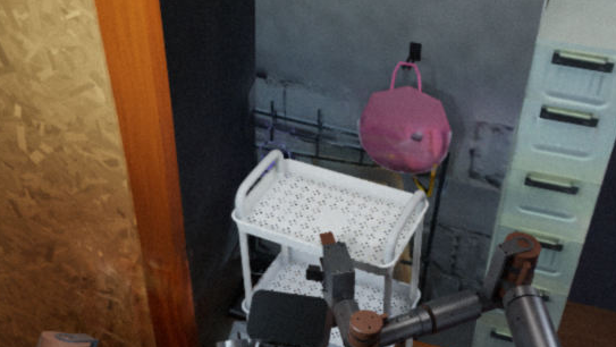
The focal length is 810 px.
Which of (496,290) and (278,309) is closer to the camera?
(278,309)

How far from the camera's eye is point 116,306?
203.9 cm

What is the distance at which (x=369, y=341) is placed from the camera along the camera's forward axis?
135.1 cm

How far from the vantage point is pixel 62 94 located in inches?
65.38

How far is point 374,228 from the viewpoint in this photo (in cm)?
170.3

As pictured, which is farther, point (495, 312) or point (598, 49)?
point (495, 312)

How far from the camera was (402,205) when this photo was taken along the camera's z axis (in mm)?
1760

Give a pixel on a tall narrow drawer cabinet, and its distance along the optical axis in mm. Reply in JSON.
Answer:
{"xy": [557, 144], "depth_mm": 1981}

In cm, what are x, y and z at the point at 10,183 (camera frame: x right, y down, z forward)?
(-67.5, 2.2, 187.5)

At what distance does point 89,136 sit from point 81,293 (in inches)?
20.39

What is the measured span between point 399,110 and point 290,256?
452 mm

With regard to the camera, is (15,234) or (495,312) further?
(495,312)

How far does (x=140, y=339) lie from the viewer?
209.9 cm

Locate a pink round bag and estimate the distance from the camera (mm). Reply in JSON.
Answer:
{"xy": [413, 145], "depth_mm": 2024}

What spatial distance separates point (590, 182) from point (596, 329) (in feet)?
4.056

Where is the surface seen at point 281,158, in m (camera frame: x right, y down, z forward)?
(-0.058, -0.034, 1.810)

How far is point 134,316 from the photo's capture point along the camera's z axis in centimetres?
204.3

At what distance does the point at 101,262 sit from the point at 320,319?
0.975 metres

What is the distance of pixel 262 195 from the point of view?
5.905 ft
